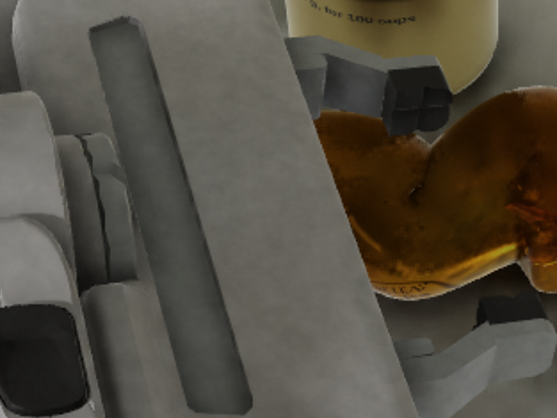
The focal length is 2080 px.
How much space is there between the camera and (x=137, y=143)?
1.837ft

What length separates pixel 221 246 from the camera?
21.00 inches

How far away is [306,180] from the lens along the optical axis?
55.1cm

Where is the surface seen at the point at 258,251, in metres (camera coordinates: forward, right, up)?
(0.533, -0.005, -0.011)

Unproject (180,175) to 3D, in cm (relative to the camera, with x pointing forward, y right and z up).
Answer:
(55.3, -2.6, 0.9)

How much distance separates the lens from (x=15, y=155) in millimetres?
513

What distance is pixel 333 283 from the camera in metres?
0.527

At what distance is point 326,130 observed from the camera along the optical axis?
0.681m

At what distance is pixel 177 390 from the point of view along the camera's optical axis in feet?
1.639

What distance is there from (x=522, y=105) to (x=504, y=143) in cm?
1.6

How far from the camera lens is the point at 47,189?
0.509 meters

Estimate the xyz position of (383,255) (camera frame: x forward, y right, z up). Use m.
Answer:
(0.665, 0.033, -0.015)

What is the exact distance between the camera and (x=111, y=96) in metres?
0.571
